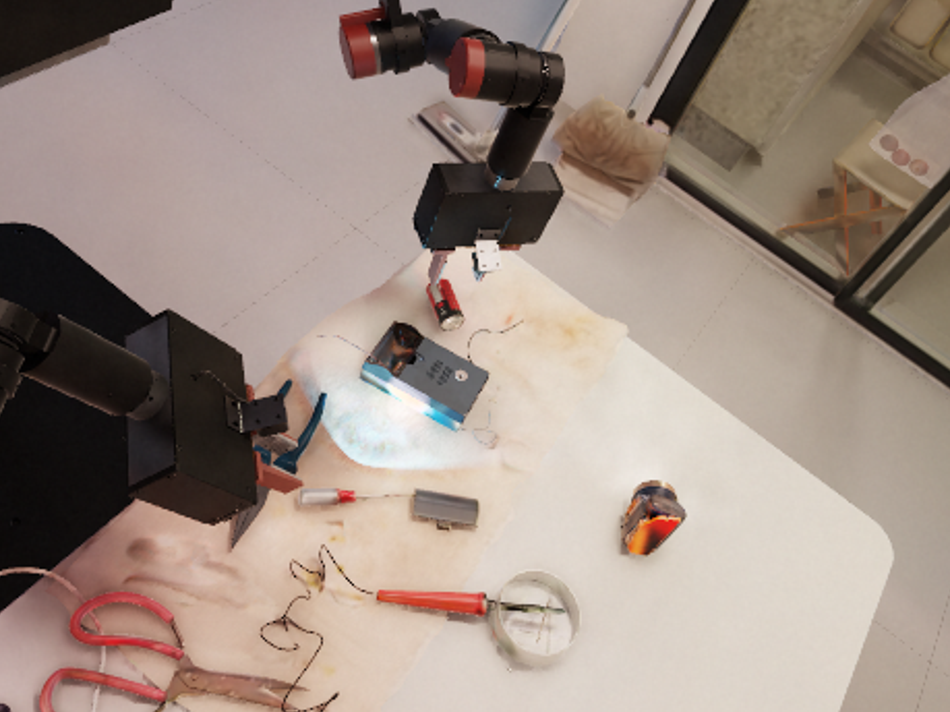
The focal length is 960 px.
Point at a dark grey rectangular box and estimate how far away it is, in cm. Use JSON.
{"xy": [454, 377], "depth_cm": 107.7}
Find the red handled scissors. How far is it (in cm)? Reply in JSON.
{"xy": [263, 692], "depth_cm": 82.9}
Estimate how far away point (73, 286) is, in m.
1.560
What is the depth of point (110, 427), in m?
1.430
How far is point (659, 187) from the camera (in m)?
2.778
